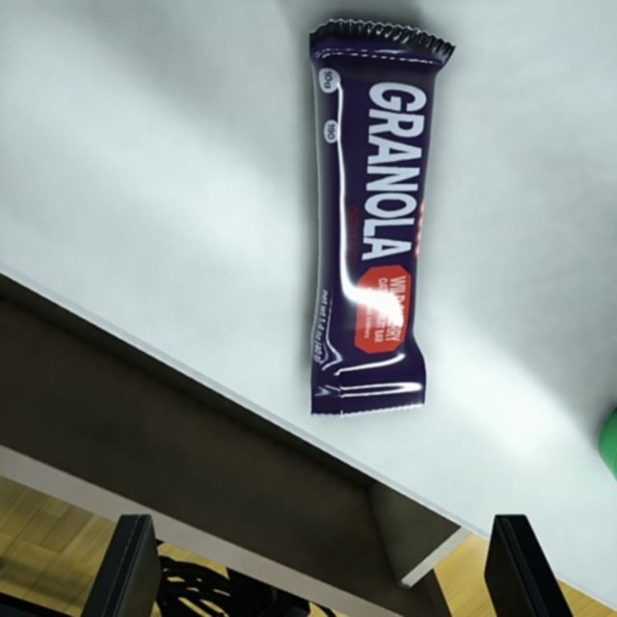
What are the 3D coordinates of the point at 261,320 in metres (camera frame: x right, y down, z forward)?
(-0.018, 0.005, 0.218)

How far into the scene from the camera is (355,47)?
166 mm

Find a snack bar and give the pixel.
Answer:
(382,132)

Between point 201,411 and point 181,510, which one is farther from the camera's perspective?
point 201,411

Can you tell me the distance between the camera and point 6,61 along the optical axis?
0.545ft

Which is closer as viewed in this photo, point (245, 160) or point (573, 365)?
point (245, 160)

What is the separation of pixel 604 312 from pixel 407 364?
3.65 inches

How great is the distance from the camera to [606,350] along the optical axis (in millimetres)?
250

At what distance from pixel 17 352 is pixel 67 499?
0.096 metres

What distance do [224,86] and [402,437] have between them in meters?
0.167

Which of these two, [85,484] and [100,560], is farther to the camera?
[100,560]

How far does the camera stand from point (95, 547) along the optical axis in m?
1.418

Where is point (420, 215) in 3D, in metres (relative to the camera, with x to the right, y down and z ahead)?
(0.039, -0.032, 0.193)

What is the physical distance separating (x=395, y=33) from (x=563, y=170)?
88 millimetres

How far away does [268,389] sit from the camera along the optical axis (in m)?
0.234

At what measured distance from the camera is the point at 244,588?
19.11 inches

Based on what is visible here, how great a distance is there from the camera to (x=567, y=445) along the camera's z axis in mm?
274

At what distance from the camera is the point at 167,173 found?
18.7 centimetres
